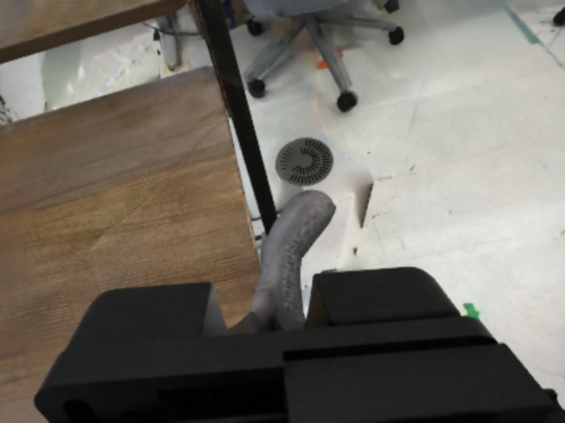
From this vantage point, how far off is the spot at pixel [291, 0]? 97.7 centimeters
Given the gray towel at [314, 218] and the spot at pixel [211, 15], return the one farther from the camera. the spot at pixel [211, 15]
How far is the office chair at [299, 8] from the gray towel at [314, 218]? 107.3 centimeters
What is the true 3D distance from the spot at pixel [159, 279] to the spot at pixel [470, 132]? 123.4 centimeters
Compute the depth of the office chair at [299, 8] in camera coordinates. 101.0 centimeters
